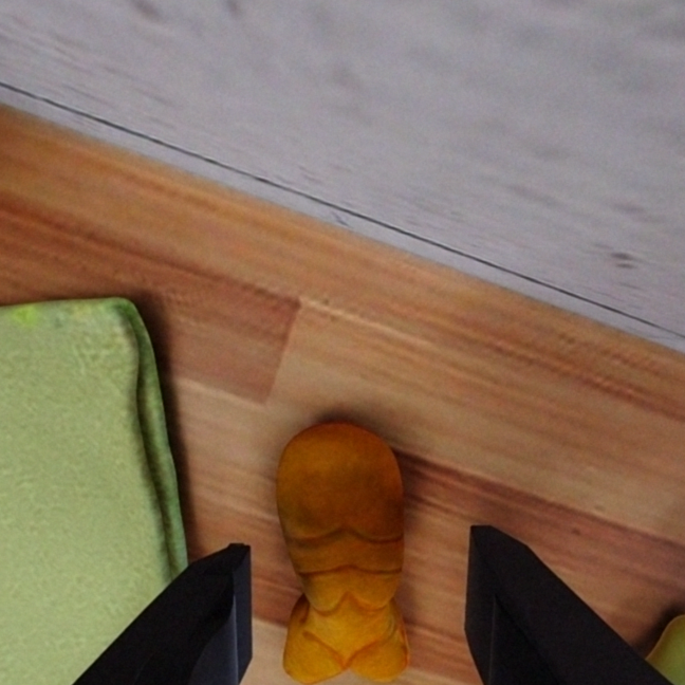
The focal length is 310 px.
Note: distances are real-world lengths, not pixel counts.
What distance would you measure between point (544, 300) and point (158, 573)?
11.9cm

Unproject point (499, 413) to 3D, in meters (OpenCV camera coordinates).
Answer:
(0.043, 0.019, 0.084)

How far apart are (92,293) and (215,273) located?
0.032m

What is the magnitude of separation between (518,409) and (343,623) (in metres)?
0.067

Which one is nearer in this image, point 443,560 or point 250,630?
point 250,630

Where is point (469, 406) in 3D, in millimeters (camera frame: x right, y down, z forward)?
(35, 17, 84)

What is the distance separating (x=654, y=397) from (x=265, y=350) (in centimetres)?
10.6

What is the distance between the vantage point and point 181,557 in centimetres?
8.2

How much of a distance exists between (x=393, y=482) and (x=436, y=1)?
2.81 inches

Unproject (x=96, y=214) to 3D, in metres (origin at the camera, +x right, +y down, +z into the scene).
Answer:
(-0.062, -0.033, 0.079)

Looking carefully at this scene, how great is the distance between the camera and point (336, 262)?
3.15 inches

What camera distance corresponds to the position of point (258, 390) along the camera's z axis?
0.083 metres

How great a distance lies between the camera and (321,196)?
62mm

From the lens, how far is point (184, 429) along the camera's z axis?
0.084 m

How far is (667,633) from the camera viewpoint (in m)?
0.085

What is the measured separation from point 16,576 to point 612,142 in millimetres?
143

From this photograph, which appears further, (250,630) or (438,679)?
(438,679)

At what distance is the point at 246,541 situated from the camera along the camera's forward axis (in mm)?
87

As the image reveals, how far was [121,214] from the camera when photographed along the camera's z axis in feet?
0.259

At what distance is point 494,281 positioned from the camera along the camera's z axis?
7.9cm
